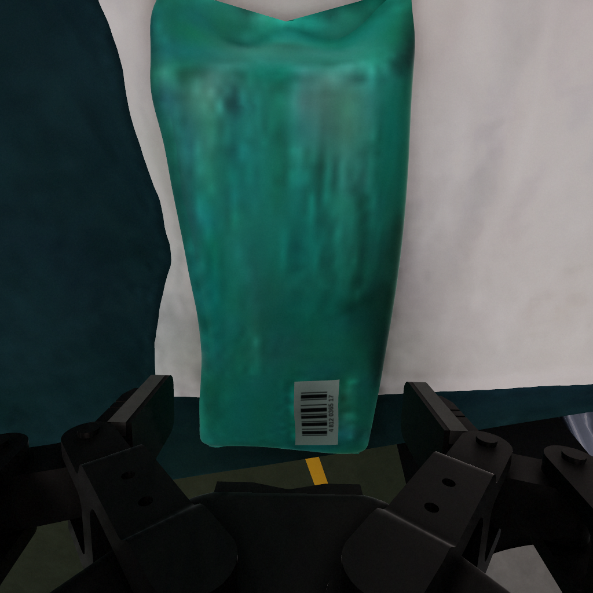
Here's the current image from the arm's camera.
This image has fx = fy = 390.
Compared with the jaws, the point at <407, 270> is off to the right.
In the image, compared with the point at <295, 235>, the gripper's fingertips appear lower.
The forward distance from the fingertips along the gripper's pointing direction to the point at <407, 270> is 50 millimeters.
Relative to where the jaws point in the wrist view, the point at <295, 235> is 61 millimeters up.
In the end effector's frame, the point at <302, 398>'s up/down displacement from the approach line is 13 millimeters down.
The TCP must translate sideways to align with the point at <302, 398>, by 6 millimeters right.
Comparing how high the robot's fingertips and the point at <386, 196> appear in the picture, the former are lower.
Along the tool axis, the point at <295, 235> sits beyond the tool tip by 6 millimeters.
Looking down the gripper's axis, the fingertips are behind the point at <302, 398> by 25 millimeters.
